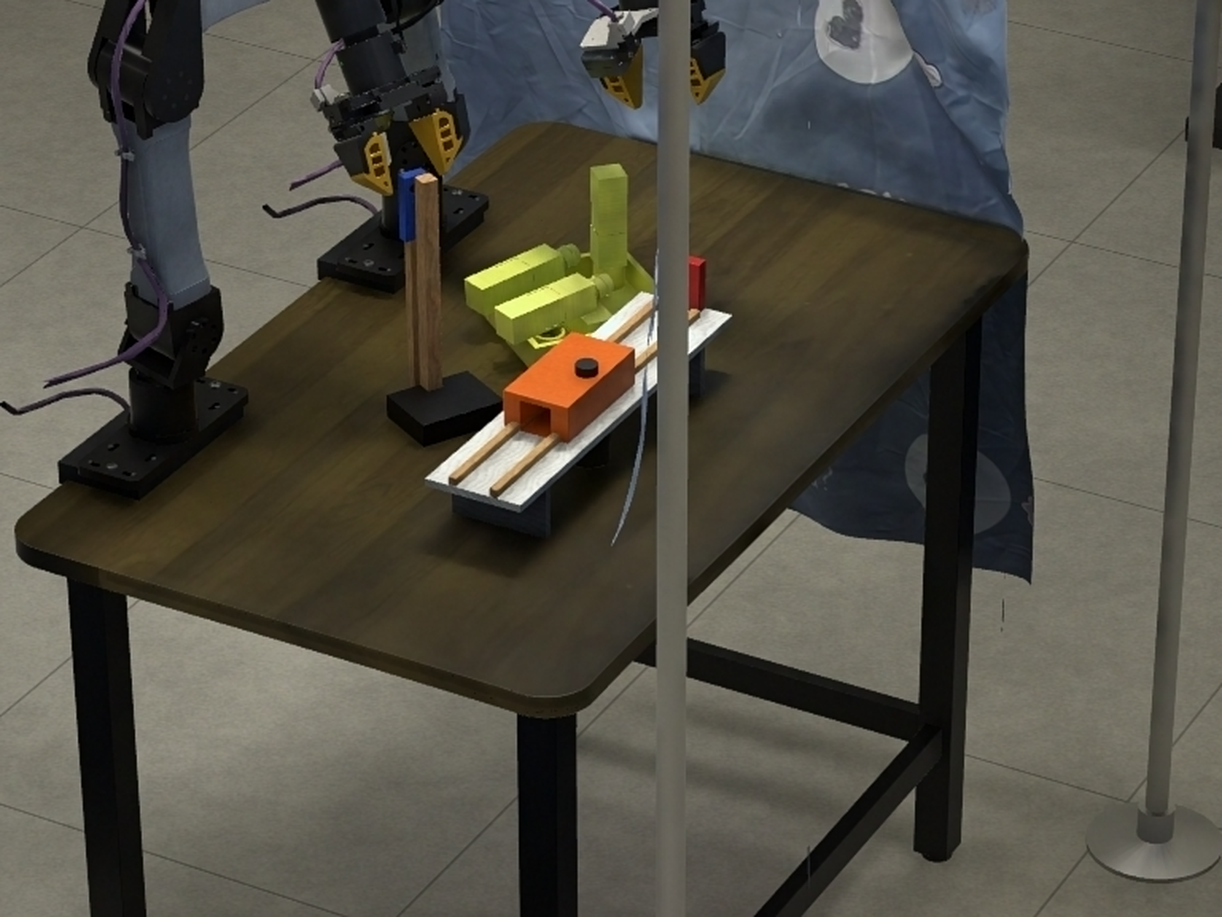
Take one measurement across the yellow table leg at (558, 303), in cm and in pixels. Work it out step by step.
True size ≈ 12.9 cm
Opposite edges: (496, 329), (612, 281)
Size in pixels = √((612 − 496)² + (329 − 281)²) = 126 px
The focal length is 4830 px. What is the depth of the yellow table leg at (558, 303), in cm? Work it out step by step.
Distance from the camera = focal length × true size / size in pixels = 4830 × 12.9 / 126 = 494.5 cm
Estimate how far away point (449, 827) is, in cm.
531.7
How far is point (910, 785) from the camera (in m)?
5.12
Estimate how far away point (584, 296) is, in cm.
470.1
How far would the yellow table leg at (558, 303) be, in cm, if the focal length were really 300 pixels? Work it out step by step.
Distance from the camera = focal length × true size / size in pixels = 300 × 12.9 / 126 = 30.7 cm
